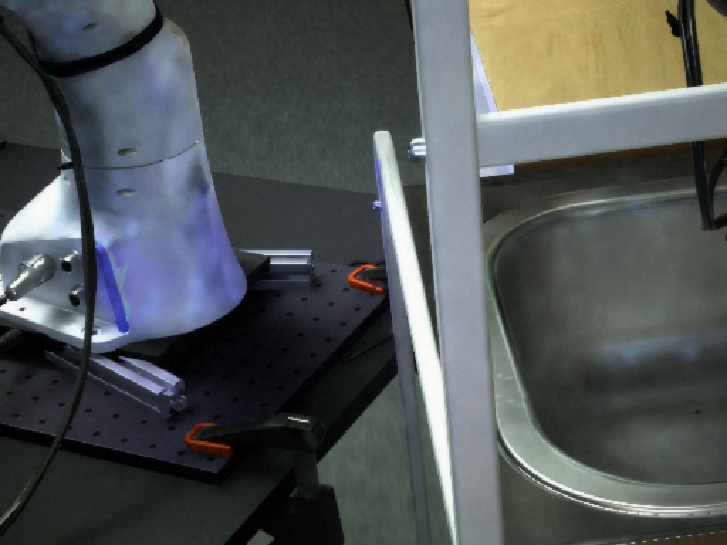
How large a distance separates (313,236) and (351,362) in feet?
0.744

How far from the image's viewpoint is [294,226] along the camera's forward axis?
1.728 m

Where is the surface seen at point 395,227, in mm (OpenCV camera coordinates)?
(20, -29, 1221)

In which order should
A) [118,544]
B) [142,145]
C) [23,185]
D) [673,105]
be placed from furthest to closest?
[23,185], [142,145], [118,544], [673,105]

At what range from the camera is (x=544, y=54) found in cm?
159.8

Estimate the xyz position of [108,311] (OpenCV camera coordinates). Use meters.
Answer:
(-0.199, 0.030, 1.486)

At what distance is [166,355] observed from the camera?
147.1 cm

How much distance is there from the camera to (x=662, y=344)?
1.406 meters

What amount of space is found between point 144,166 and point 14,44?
0.132 meters

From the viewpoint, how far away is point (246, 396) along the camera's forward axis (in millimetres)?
1456

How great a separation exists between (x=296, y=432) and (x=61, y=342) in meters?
0.251

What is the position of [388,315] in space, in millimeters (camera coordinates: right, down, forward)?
(20, 36, 1568)

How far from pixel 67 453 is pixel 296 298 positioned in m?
0.251

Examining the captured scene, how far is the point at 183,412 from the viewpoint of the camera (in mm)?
1445

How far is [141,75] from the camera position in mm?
1402

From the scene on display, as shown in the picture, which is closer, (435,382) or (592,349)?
(435,382)

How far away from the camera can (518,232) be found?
133.0cm

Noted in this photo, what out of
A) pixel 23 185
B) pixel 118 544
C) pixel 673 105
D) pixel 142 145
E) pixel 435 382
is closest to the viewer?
pixel 673 105

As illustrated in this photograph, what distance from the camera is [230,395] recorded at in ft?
4.789

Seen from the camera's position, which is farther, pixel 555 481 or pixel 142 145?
pixel 142 145

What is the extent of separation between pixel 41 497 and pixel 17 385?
146mm

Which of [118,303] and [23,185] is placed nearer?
[118,303]
